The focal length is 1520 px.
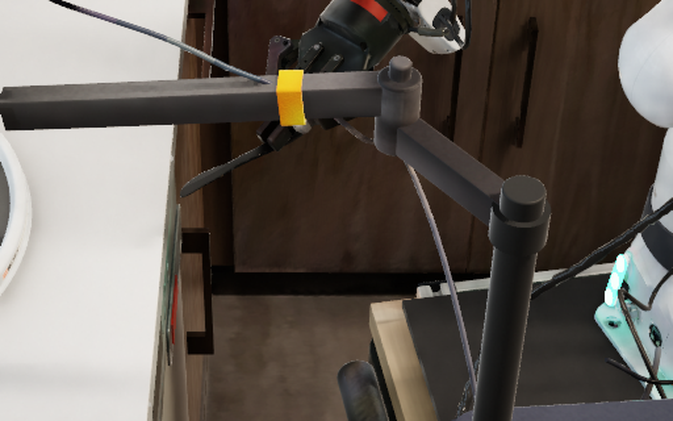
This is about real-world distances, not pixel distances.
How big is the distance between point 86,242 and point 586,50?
1019 mm

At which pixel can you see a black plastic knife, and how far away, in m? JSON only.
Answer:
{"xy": [200, 180], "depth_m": 1.403}

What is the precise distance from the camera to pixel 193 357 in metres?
2.13

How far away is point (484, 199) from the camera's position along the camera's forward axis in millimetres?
1035

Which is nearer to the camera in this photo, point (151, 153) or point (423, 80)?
point (151, 153)

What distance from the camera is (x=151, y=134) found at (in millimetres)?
1572

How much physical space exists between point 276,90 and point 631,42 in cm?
34.8

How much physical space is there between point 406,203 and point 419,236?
0.08 metres

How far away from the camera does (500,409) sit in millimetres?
1137

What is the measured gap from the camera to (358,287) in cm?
262.2

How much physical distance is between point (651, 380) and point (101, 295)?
501mm

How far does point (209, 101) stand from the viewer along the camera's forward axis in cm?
108.5

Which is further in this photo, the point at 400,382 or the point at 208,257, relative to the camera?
the point at 208,257

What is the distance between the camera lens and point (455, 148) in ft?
3.50

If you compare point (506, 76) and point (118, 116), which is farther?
point (506, 76)

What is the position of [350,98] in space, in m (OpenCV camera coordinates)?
(0.010, -0.080, 1.075)

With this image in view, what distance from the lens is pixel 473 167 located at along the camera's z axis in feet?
3.45

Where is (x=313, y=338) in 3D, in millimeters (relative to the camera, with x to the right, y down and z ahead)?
(-38, 214, 2530)
